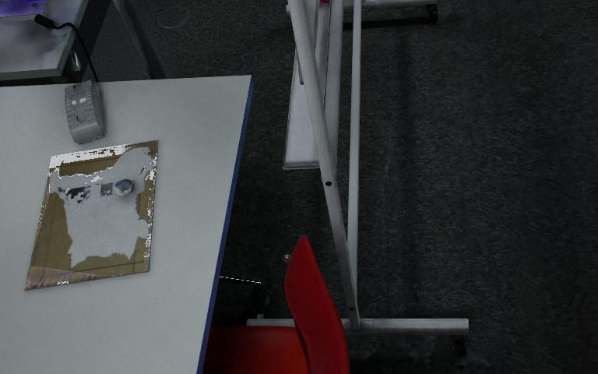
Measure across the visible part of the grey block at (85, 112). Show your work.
Physical size: about 6.8 cm
Edges: (66, 115), (101, 110)
Size in pixels = sqrt((101 - 66)^2 + (115 - 110)^2) = 35 px
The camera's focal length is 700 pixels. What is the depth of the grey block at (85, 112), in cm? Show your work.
Depth = focal length * physical size / size in pixels = 700 * 6.8 / 35 = 136.0 cm
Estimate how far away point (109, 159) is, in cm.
131.3
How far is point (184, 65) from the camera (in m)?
2.579
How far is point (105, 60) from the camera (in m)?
2.664
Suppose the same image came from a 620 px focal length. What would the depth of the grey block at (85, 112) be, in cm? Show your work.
Depth = focal length * physical size / size in pixels = 620 * 6.8 / 35 = 120.5 cm
